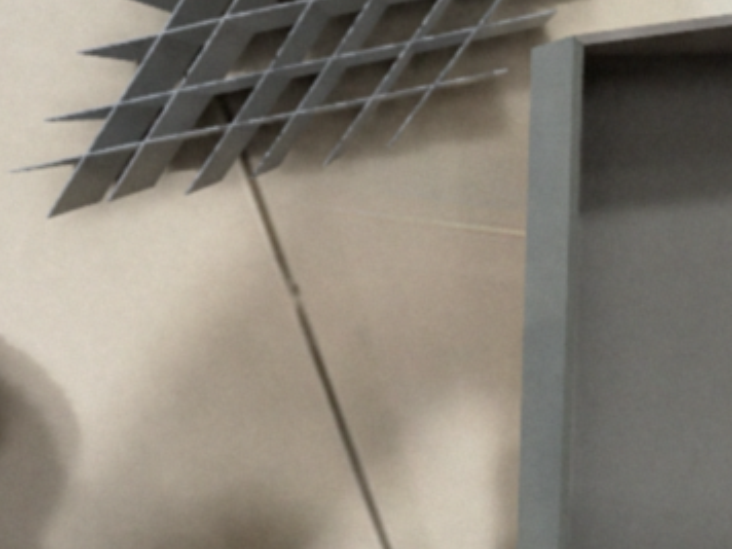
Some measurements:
**Does the camera see the spot at pixel [369, 288] at a greater distance than the spot at pixel [663, 260]?
A. No
B. Yes**
B.

**Depth estimate for the spot at pixel [406, 260], please.
A. 24 cm
B. 52 cm**
A.

**the camera and the spot at pixel [700, 245] less than 20 cm apart?
A. No
B. Yes**
B.

**Which object, the spot at pixel [202, 278] or the spot at pixel [708, 397], has more distance to the camera?
A. the spot at pixel [202, 278]
B. the spot at pixel [708, 397]**
A.

**Give the depth of the spot at pixel [580, 227] relative to the camera.
A. 8 cm
B. 14 cm**
A.

